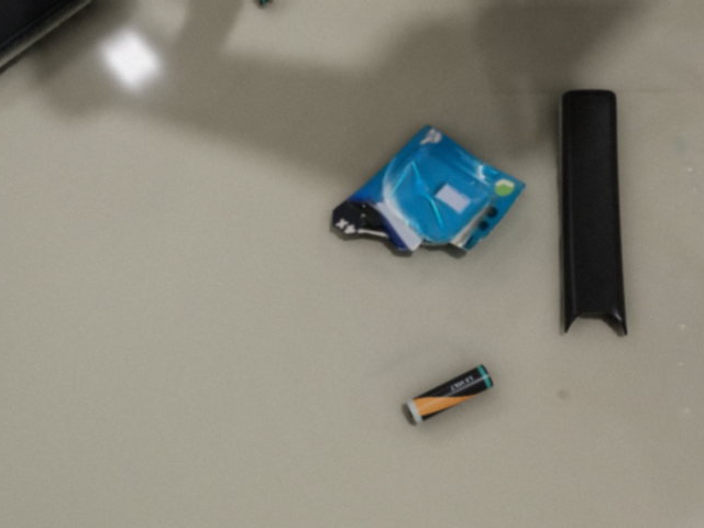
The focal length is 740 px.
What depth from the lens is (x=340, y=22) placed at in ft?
1.793

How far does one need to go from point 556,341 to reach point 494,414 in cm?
5.6

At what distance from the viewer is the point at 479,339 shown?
17.28 inches

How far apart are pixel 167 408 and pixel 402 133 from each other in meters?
0.233

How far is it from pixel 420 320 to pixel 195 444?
0.152 m

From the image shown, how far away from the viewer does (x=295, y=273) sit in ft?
1.553

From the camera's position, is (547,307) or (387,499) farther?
(547,307)

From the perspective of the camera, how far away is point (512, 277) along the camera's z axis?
0.451 m

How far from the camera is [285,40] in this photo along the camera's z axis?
0.547 meters

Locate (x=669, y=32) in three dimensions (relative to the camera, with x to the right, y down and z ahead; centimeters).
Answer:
(21.7, -15.9, 50.2)

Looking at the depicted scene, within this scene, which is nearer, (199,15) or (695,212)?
(695,212)

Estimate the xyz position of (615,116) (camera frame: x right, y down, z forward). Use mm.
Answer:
(167, -94, 466)

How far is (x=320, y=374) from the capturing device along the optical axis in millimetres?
445

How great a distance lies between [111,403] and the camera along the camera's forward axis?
0.458 m

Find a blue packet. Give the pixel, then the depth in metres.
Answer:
(438, 202), 0.461 metres

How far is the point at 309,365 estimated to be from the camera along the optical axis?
1.470 ft

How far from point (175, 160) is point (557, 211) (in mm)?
261

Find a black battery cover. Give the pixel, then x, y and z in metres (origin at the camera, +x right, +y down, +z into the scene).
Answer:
[591,142], at (0.150, -0.076, 0.461)

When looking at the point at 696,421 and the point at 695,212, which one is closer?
the point at 696,421
